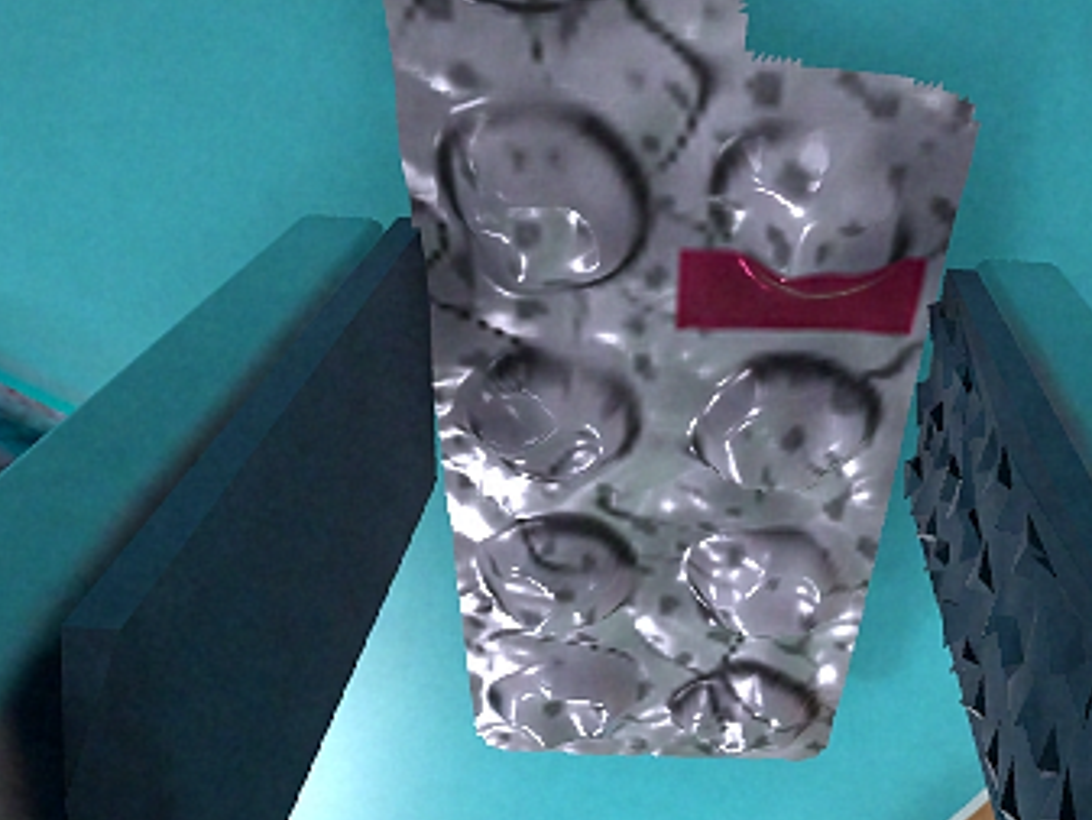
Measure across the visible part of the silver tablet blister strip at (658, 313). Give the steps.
True size ≈ 3.6 cm
Endpoints: (431, 341), (938, 279)
Apparent size = √((938 − 431)² + (341 − 279)²) = 511 px
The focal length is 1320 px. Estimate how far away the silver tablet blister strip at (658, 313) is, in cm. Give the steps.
Distance = focal length × true size / apparent size = 1320 × 3.6 / 511 = 9.3 cm
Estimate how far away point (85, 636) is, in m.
0.045
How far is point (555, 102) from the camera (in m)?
0.082
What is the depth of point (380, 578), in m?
0.083
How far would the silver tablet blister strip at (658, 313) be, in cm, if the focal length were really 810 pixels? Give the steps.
Distance = focal length × true size / apparent size = 810 × 3.6 / 511 = 5.7 cm
